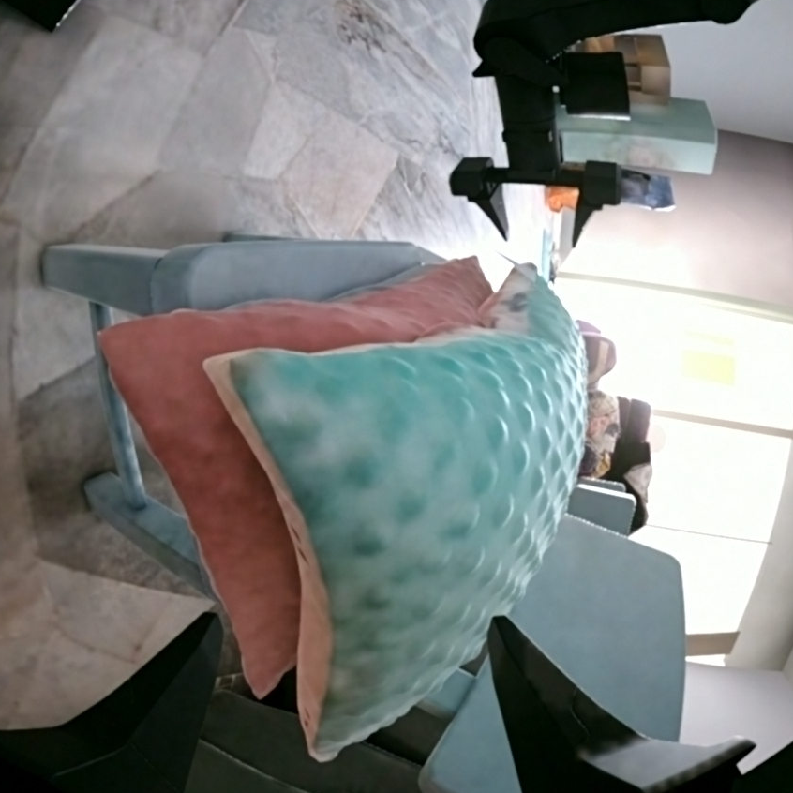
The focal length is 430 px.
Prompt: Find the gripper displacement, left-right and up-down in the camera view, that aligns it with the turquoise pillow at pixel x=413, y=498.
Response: right 1.8 cm and up 2.6 cm

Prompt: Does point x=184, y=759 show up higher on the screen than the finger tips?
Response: no

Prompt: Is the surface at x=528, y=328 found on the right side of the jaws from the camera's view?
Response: yes

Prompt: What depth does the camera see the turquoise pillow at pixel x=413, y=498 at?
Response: 13.1 cm

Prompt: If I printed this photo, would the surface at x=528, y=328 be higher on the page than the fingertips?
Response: yes

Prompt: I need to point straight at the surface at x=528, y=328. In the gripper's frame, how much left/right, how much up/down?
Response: right 12.7 cm and up 4.1 cm

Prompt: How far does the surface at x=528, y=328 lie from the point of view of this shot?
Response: 31.7 cm

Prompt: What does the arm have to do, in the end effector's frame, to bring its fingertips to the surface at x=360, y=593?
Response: right 0.1 cm, down 1.1 cm and forward 2.7 cm

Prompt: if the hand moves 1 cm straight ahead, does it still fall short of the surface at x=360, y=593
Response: yes

